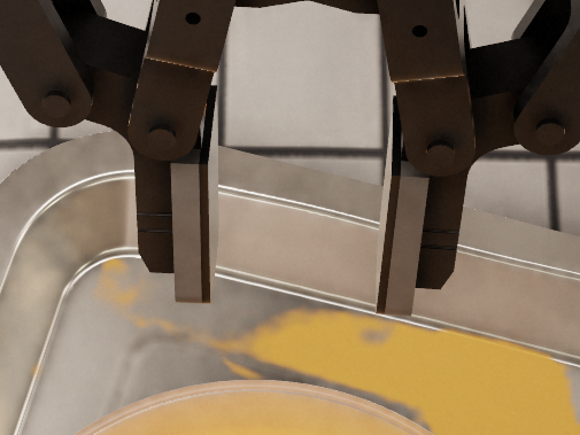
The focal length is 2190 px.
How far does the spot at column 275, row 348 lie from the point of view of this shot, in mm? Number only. 483
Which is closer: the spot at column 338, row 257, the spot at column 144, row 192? spot at column 144, row 192
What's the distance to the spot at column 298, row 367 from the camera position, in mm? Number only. 481
